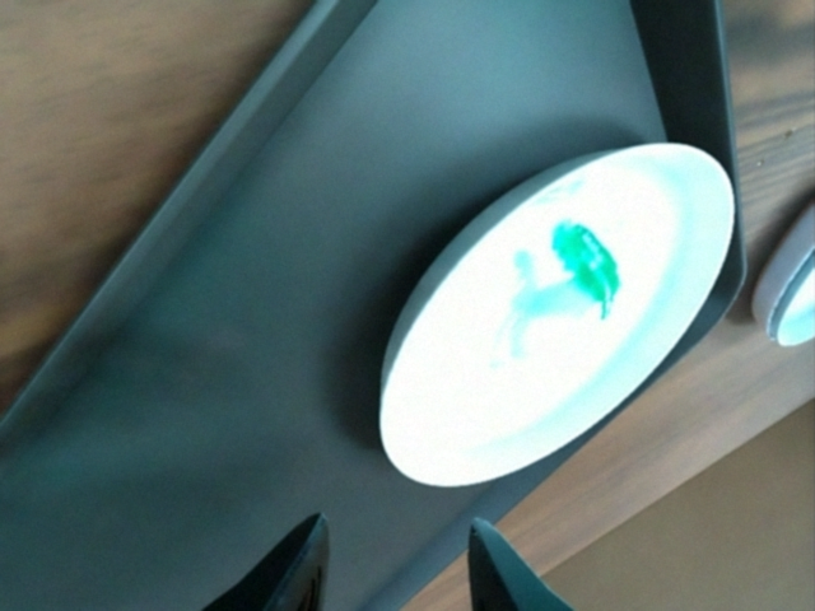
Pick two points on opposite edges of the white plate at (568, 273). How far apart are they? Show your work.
Physical size ~ 17.6 cm
Opposite edges: (393, 463), (704, 152)
Size in the image = sqrt((704 - 393)**2 + (463 - 152)**2) = 440 px
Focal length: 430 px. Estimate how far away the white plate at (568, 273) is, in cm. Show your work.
Distance from the camera = focal length * physical size / size in the image = 430 * 17.6 / 440 = 17.2 cm
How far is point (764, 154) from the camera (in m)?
0.22
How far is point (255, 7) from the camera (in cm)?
9.5
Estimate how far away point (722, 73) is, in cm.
14.2
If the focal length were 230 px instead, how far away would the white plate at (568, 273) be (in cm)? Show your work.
Distance from the camera = focal length * physical size / size in the image = 230 * 17.6 / 440 = 9.2 cm
